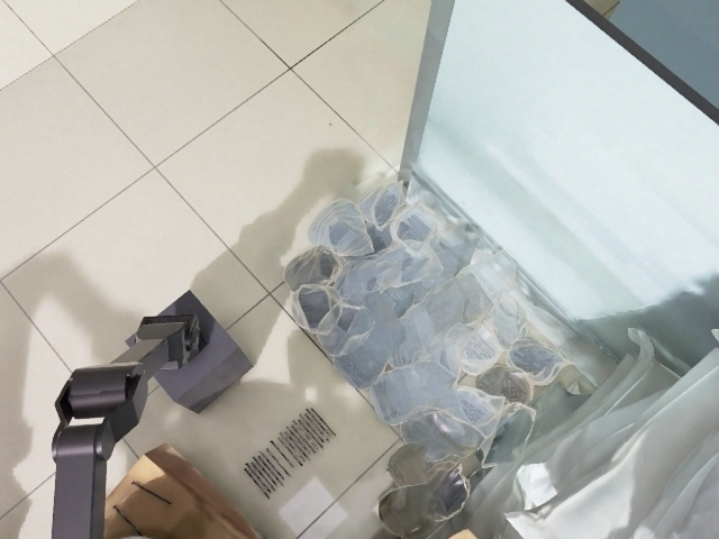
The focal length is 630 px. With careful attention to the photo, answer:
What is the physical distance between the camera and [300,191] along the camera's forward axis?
1.405 meters

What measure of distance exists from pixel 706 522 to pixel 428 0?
1412 mm

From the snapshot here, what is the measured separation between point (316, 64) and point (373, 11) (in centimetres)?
21.3

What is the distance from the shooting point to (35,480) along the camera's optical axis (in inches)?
46.97

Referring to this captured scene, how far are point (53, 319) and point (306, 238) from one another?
1.795ft

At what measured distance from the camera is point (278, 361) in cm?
128.1

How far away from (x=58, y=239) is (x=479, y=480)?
1000 millimetres

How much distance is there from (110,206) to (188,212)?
6.73 inches

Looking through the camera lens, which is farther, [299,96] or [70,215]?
[299,96]

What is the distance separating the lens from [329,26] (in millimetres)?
1553

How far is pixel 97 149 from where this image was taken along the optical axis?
142.3 centimetres

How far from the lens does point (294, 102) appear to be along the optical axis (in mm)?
1479

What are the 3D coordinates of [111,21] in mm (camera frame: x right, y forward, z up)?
(-607, 1538, 607)

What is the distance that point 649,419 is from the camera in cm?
70.0

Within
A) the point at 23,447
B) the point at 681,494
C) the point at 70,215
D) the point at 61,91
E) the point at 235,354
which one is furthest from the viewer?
the point at 61,91

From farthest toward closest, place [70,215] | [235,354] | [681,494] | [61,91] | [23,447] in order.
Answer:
[61,91] → [70,215] → [23,447] → [235,354] → [681,494]

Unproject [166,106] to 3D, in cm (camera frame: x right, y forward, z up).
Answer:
(-45.0, 146.6, 38.2)

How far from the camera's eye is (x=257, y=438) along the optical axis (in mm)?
1230

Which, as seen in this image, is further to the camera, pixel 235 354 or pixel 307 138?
pixel 307 138

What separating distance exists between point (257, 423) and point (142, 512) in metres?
0.300

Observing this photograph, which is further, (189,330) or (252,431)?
(252,431)

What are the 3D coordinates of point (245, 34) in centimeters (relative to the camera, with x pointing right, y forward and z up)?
(-27.9, 153.8, 57.7)

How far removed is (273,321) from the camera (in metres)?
1.307
